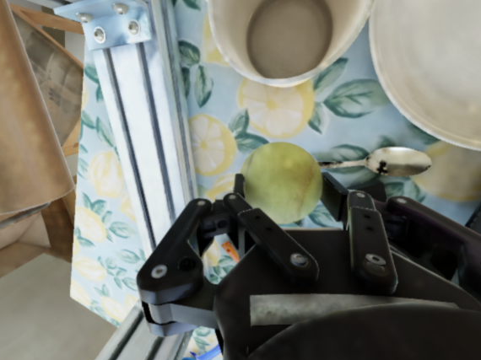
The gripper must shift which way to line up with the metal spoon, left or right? Right.
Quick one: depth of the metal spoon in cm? Approximately 18.3 cm.
